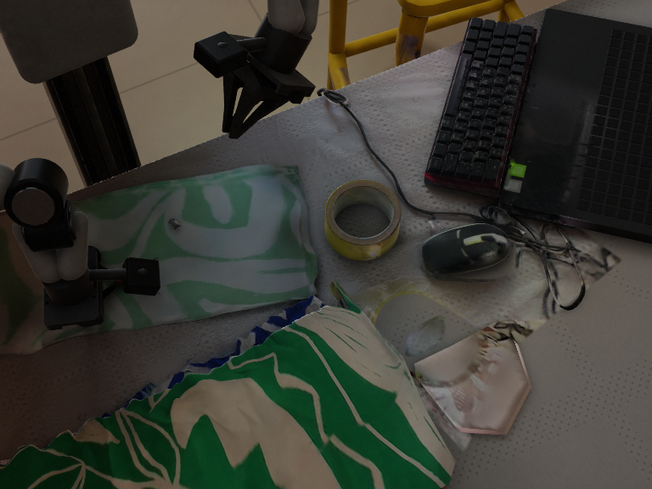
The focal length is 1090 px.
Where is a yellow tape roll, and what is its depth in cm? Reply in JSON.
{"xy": [357, 250], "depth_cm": 143.4}
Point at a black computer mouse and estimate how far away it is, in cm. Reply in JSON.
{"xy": [466, 248], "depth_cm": 142.4}
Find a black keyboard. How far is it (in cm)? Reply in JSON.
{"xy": [493, 95], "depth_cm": 154.7}
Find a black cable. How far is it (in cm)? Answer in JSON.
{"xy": [506, 228], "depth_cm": 146.7}
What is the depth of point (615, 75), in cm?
157.5
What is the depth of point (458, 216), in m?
1.49
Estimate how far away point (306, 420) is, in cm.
124.4
